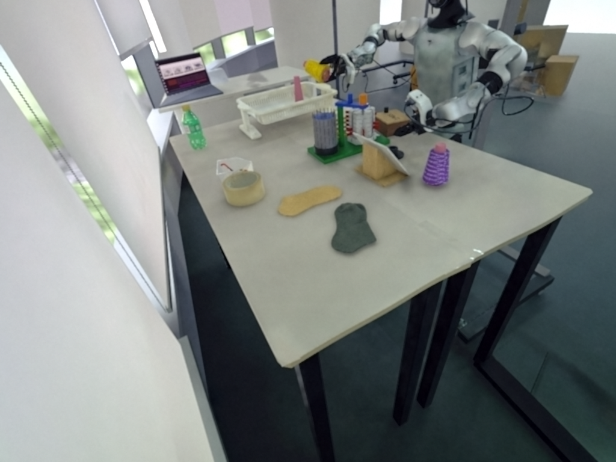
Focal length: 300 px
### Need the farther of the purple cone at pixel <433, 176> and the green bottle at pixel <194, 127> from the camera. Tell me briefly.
I'd go with the green bottle.

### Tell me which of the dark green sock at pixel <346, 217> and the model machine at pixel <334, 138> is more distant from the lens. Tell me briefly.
It's the model machine.

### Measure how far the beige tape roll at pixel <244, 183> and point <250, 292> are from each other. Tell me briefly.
approx 405 millimetres

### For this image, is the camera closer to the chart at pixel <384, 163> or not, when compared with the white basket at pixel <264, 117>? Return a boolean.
true

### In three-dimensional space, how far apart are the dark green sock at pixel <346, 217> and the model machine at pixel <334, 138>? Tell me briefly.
Estimated: 351 millimetres.

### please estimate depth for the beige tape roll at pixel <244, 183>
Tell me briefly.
870 millimetres.

